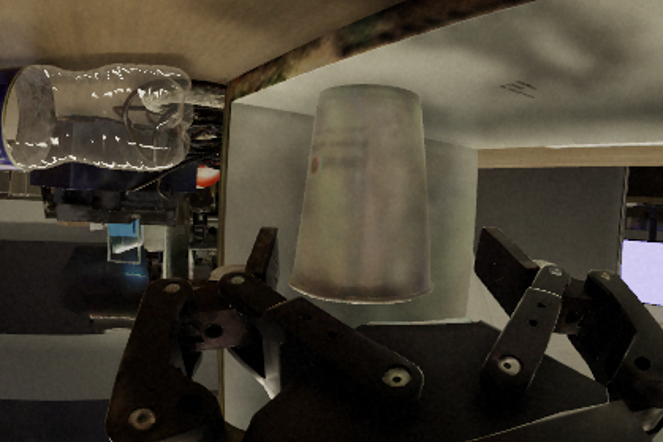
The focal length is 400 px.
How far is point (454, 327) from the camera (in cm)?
9.4
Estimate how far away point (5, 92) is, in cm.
17.8
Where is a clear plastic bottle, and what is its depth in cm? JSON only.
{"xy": [138, 105], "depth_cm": 19.2}
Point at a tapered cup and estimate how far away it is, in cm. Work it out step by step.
Pixel: (353, 195)
Edges: (360, 83), (360, 304)
Size in the image = 304 - 83 = 221 px
Physical size ≈ 10.9 cm
Distance = focal length × physical size / size in the image = 400 × 10.9 / 221 = 19.7 cm
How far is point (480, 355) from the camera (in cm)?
8.3
